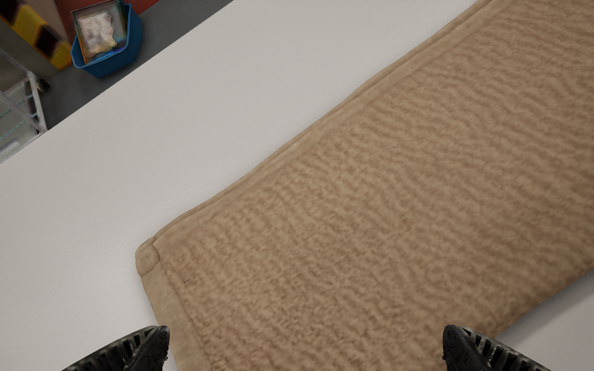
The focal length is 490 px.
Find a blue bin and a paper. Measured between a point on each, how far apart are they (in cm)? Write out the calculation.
Blue bin: at (112, 66), depth ≈ 179.9 cm
Paper: at (101, 28), depth ≈ 181.9 cm
Gap in the image plane ≈ 15.1 cm
Depth gap = 181.9 - 179.9 = 2.0 cm
Distance = √(gap in the image plane² + depth gap²) = √(15.1² + 2.0²) = 15.2 cm
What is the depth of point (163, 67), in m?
0.413
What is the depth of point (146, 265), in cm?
29.1
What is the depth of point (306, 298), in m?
0.261
